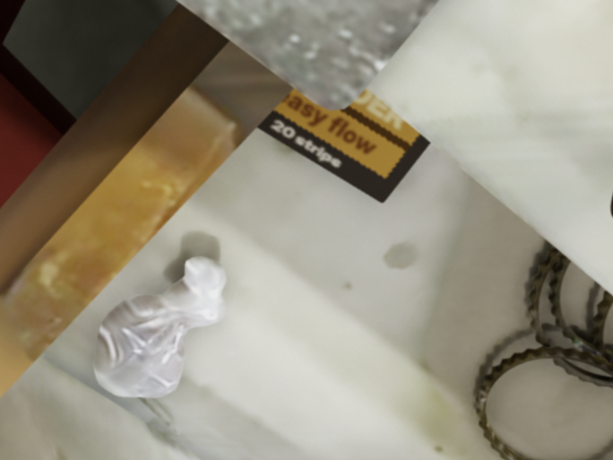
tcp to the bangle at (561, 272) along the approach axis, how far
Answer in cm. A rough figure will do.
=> 22 cm ahead.
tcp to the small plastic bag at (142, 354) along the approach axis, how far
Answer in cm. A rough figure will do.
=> 21 cm ahead.
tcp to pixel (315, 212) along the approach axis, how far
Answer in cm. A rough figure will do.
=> 23 cm ahead.
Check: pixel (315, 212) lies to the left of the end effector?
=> Nope
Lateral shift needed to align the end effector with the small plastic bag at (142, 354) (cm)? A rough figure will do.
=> From here, 3 cm left.
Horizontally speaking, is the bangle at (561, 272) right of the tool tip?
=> Yep
